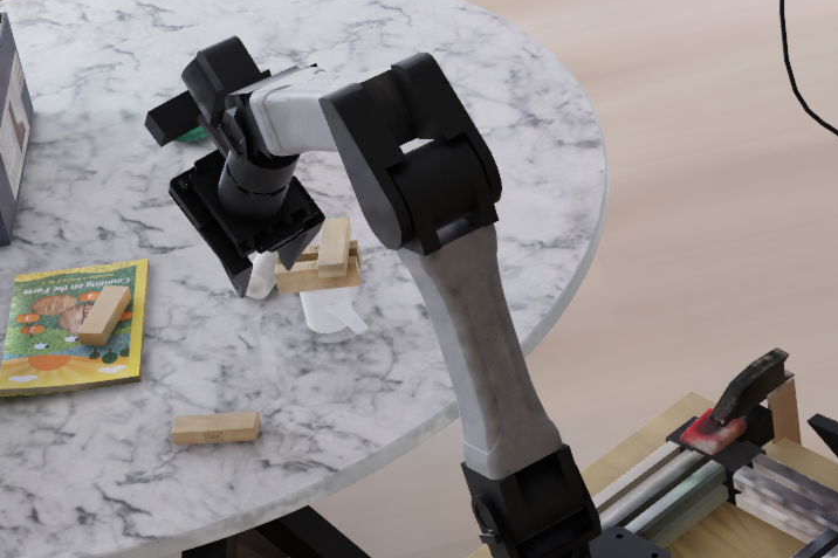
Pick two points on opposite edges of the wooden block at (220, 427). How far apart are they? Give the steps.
Physical size: about 7.8 cm
Endpoints: (172, 430), (260, 425)
Size in pixels = sqrt((260 - 172)^2 + (430 - 425)^2) = 88 px
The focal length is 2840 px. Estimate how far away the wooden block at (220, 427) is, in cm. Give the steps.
Depth = focal length * physical size / size in pixels = 2840 * 7.8 / 88 = 251.7 cm
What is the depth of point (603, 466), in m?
2.47
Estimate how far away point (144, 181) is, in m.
2.89
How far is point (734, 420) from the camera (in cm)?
241.3
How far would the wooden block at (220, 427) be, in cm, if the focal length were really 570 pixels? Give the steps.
Depth = focal length * physical size / size in pixels = 570 * 7.8 / 88 = 50.5 cm
